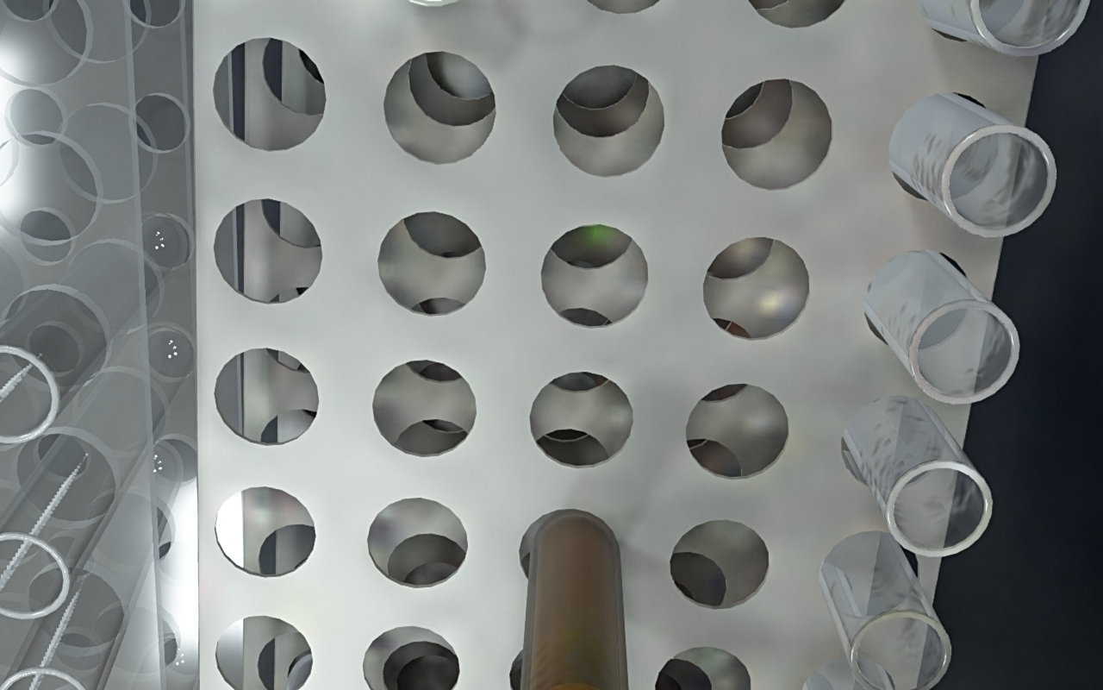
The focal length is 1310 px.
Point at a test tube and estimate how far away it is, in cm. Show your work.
Position in the image: (906, 456)
Endpoints: (874, 499), (962, 450)
Span in the image = √((962 − 874)² + (499 − 450)²) = 101 px
Real span ≈ 1.1 cm
Distance = focal length × real span / span in the image = 1310 × 1.1 / 101 = 14.3 cm
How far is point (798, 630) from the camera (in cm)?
17.2
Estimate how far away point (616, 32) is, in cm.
14.7
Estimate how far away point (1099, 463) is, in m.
0.231
